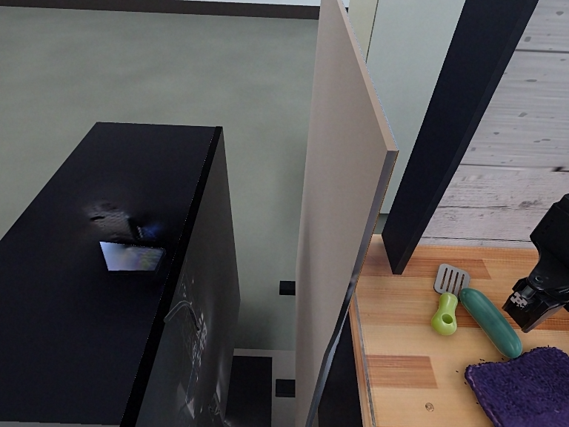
Prompt: depth from camera for the point at (73, 111)
Give it in m.
Response: 1.66 m or so.

Prompt: depth from camera for the green cucumber at pixel (490, 325)
Give it in m.
Response: 0.33 m or so.

Prompt: depth from camera for the point at (285, 164)
Give it in m.
Response: 1.41 m or so.

Prompt: depth from camera for the point at (522, 325)
Give it in m.
Response: 0.28 m or so.

Prompt: depth from camera for the point at (248, 90)
Give it in m.
Response: 1.89 m or so.

